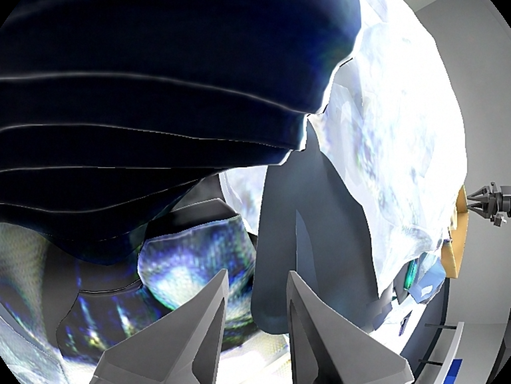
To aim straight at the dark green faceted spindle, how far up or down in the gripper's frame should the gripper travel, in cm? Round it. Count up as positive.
-10
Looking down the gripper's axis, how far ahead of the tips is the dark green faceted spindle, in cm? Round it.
8
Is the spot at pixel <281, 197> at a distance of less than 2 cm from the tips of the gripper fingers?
No
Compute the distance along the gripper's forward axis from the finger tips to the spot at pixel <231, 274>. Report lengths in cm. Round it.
1
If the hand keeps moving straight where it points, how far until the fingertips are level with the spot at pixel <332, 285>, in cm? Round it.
2
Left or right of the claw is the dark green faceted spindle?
right
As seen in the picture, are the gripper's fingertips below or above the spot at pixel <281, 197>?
Below
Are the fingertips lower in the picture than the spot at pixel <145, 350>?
No
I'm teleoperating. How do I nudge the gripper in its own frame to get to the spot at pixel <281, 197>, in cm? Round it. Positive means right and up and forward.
[1, 3, 3]
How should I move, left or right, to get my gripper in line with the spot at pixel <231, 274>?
left
